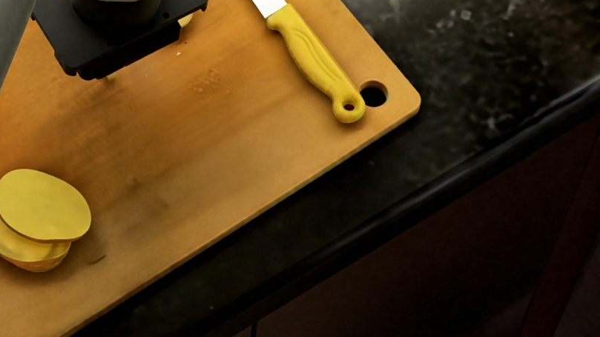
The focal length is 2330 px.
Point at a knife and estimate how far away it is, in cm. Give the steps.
Location: (304, 41)
Edges: (264, 21), (287, 3)
Apparent size = sqrt((287 - 264)^2 + (21 - 3)^2) = 29 px
True size ≈ 2.1 cm
Depth = focal length * true size / apparent size = 2330 * 2.1 / 29 = 168.7 cm
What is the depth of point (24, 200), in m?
1.477
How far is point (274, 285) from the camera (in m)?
1.492
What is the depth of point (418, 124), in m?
1.551
